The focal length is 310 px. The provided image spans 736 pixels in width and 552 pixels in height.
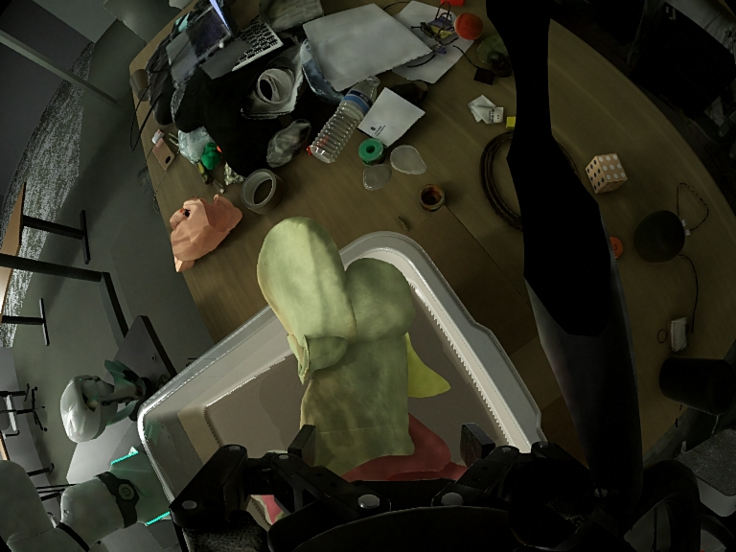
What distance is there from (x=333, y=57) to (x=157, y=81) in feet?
2.38

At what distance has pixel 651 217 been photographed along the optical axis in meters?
0.38

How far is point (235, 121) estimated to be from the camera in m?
0.57

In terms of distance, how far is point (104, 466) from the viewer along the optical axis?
599 mm

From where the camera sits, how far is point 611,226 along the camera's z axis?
0.47m

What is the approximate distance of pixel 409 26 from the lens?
0.63 m

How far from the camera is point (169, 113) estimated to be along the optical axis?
0.76 m

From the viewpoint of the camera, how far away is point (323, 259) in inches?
7.31

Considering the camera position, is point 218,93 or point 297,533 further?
point 218,93

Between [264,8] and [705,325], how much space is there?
1459 millimetres

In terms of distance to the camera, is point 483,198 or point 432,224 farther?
point 483,198

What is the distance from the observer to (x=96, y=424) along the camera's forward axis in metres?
0.37

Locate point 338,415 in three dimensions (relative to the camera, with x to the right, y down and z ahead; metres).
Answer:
(-0.019, 0.090, 0.187)

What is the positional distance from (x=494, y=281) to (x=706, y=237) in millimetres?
659

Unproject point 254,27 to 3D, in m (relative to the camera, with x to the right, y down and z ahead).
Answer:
(-0.346, -0.757, 0.687)

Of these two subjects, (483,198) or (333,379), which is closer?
(333,379)

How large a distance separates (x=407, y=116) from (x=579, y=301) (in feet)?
2.10
